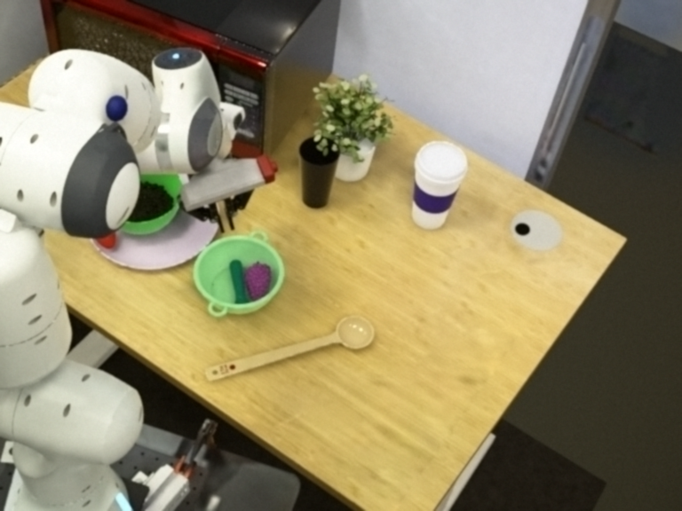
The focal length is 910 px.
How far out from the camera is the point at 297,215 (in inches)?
69.37

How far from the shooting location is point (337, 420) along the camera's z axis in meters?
1.503

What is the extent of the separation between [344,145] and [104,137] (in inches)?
33.79

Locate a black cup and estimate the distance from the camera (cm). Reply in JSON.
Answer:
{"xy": [310, 160], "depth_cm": 174.4}

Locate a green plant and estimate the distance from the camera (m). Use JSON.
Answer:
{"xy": [352, 164], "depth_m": 1.774}

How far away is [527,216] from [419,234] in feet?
0.739

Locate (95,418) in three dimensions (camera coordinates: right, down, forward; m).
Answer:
(-0.277, 0.184, 1.031)

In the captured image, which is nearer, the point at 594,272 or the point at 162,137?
the point at 162,137

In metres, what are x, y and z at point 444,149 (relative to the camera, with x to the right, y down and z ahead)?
(0.190, -0.195, 1.676)

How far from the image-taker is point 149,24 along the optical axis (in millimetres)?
1630

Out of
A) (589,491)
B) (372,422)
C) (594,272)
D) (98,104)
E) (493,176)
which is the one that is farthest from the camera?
(589,491)

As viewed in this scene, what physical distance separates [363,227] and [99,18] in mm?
626

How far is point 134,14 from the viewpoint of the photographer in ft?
5.368

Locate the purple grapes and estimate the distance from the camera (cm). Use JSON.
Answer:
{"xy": [256, 280], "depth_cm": 161.6}

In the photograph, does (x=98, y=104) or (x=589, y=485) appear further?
(x=589, y=485)

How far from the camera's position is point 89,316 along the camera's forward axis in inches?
62.46

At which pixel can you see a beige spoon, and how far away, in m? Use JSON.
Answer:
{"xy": [352, 336], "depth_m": 1.602}

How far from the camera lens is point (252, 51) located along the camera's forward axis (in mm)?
1603

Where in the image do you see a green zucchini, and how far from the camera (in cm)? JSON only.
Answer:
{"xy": [243, 298], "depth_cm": 159.7}

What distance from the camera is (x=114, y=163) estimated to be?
33.70 inches

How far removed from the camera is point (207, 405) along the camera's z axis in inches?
59.94

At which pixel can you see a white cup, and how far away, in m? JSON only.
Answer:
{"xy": [426, 205], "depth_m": 1.702}

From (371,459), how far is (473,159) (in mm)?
715
